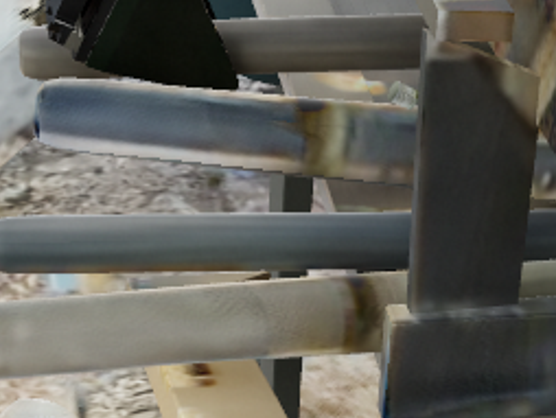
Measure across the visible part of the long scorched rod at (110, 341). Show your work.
True span ≈ 3.0 cm
Opposite edges: (107, 293), (112, 369)
Span in pixels = √((112 - 107)² + (369 - 293)²) = 76 px
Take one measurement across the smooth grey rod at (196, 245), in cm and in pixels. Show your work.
True span ≈ 2.5 cm
Opposite edges: (196, 214), (197, 271)
Span in pixels = √((197 - 196)² + (271 - 214)²) = 57 px
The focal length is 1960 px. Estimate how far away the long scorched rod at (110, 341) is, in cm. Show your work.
Depth = focal length · true span / span in pixels = 1960 · 3.0 / 76 = 77.4 cm
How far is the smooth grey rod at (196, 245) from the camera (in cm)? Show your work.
Depth = focal length · true span / span in pixels = 1960 · 2.5 / 57 = 86.0 cm
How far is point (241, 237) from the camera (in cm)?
84.8
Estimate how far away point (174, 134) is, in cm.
89.3
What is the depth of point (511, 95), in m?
0.725
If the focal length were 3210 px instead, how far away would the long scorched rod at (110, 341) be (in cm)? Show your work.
Depth = focal length · true span / span in pixels = 3210 · 3.0 / 76 = 126.7 cm
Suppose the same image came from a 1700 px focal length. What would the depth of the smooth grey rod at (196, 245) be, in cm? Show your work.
Depth = focal length · true span / span in pixels = 1700 · 2.5 / 57 = 74.6 cm
